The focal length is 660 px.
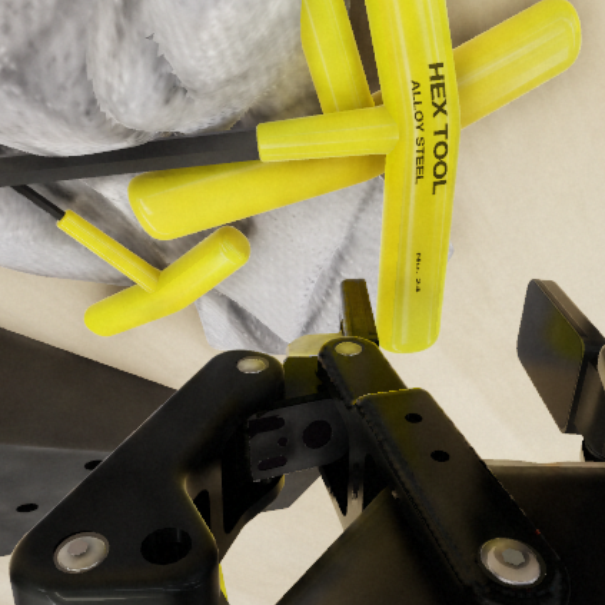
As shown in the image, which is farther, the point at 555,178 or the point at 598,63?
the point at 555,178

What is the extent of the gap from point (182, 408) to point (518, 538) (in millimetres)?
54

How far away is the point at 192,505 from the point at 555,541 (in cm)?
4.6

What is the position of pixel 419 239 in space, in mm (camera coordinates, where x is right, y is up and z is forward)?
(31, 17, 173)

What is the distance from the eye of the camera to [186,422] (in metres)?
0.102

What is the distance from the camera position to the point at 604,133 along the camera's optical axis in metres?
0.221

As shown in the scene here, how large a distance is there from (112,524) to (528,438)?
1.106 feet

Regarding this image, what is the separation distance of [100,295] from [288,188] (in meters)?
0.108

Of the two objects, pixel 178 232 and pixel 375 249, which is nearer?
pixel 178 232

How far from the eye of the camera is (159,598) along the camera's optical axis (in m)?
0.074

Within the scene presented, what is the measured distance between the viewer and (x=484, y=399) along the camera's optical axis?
1.122 feet

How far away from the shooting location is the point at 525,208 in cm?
24.3

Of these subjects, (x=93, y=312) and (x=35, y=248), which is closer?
(x=35, y=248)

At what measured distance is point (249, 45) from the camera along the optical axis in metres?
0.141

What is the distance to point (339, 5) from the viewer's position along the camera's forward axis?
15.7cm

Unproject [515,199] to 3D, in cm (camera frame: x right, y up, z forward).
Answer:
(7.8, 3.8, 23.9)

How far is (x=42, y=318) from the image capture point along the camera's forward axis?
0.263m
